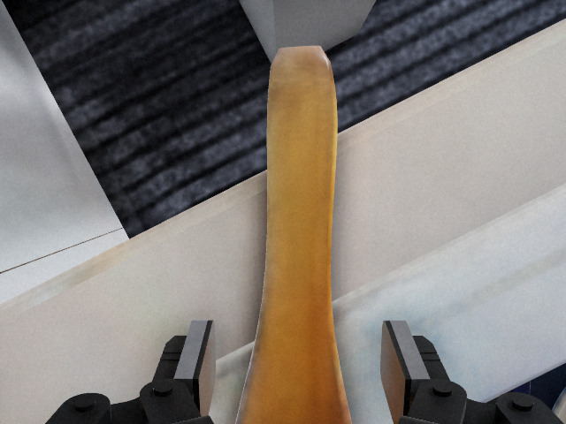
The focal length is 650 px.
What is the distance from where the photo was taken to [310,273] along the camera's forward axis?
0.216 m

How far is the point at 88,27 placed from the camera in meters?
1.018

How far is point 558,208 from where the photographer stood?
0.735 feet

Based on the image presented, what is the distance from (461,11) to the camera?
3.336 ft

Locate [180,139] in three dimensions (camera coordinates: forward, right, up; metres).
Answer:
(1.030, -0.161, 0.115)

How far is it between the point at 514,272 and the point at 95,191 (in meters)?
0.759

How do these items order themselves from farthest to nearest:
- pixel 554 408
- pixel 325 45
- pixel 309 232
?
pixel 325 45, pixel 554 408, pixel 309 232

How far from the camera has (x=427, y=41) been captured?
3.346 feet

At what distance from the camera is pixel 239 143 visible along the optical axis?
3.379 ft

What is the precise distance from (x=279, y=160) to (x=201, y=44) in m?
0.852

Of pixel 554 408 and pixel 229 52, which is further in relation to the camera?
pixel 229 52

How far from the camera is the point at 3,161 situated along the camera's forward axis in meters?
0.651

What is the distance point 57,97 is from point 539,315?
0.937 metres

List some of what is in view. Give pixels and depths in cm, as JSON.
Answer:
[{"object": "wooden spatula", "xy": [308, 137], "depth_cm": 21.3}]

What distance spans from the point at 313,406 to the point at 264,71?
2.802 feet

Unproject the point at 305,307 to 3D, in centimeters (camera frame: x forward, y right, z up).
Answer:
(21.7, 0.7, -3.2)

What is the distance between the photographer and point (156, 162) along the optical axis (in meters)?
1.032

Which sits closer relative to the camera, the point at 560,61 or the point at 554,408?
the point at 560,61
